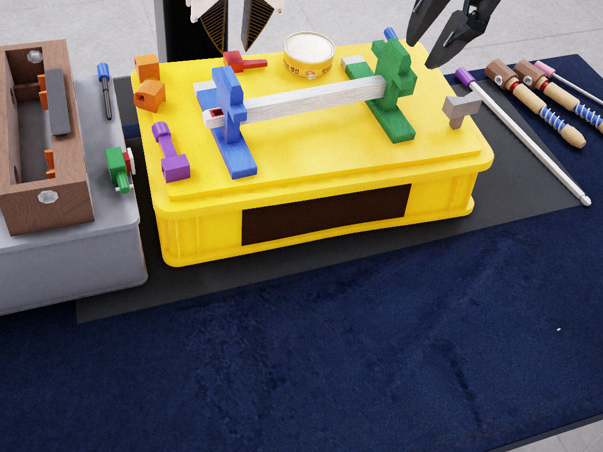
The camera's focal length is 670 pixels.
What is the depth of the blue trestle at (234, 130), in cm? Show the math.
True span ~ 13.3 cm
Edges: (211, 76), (254, 174)
Apparent span = sqrt((254 - 211)**2 + (174 - 76)**2) = 107 px
Distance = focal length * true span / apparent span = 670 * 13.3 / 107 = 83.3 cm
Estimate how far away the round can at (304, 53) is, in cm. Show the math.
True span ~ 7.2 cm
Edges: (283, 49), (333, 60)
Apparent span = sqrt((333 - 283)**2 + (60 - 49)**2) = 51 px
Distance = focal length * true span / apparent span = 670 * 7.2 / 51 = 94.6 cm
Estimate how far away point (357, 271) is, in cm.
86.9
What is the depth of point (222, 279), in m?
0.841
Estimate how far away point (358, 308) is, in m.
0.830
